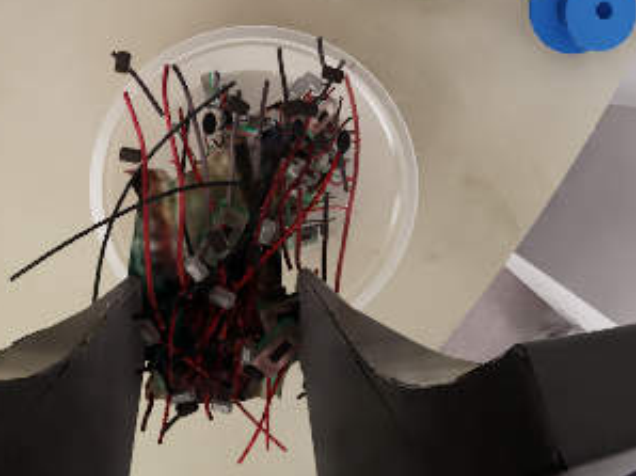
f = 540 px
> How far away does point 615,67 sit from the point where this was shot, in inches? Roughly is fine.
11 inches.
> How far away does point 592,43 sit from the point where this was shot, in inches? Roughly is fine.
10 inches.
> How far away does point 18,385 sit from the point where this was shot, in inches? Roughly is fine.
2 inches.
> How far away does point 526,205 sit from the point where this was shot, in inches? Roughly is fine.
11 inches.
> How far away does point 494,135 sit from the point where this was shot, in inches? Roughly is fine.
11 inches.
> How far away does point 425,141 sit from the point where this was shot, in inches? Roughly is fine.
11 inches.
